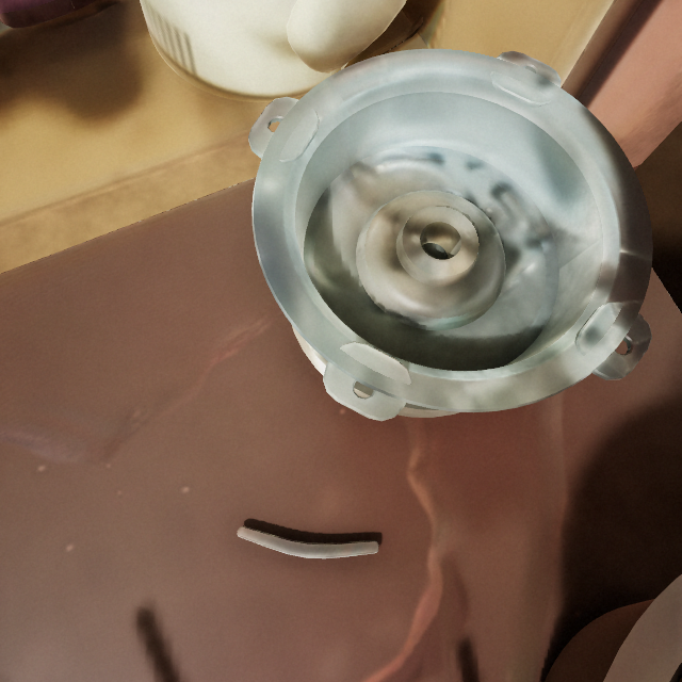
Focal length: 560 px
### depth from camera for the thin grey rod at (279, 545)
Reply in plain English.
The depth at the thin grey rod at (279, 545) is 16.7 cm.

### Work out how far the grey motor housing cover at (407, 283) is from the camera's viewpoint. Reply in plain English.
The camera's distance to the grey motor housing cover at (407, 283) comes out to 15.6 cm.

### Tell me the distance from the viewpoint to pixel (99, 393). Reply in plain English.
From the viewpoint of this photo, pixel (99, 393) is 18.3 cm away.

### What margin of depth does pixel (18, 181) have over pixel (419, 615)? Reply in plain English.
Subtracting the depth of pixel (419, 615) from that of pixel (18, 181) gives 9.2 cm.

